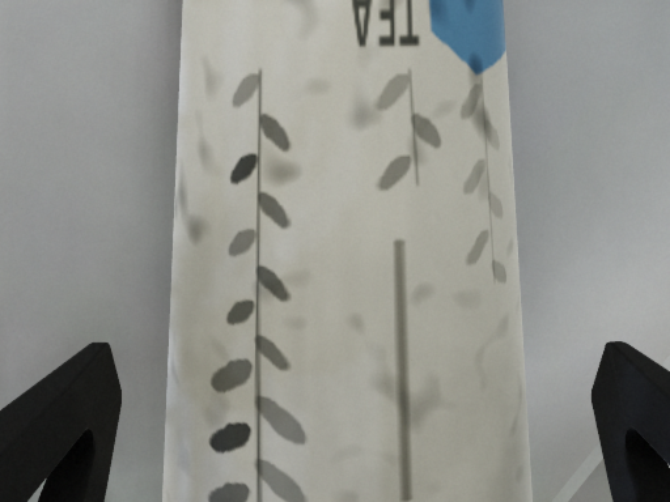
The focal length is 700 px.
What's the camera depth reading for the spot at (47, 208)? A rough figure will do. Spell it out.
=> fourteen centimetres
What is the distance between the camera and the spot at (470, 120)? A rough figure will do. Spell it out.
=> ten centimetres
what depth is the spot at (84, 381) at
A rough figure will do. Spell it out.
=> eleven centimetres
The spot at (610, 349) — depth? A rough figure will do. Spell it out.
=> twelve centimetres
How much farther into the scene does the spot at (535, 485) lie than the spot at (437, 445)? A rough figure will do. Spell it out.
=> fifteen centimetres
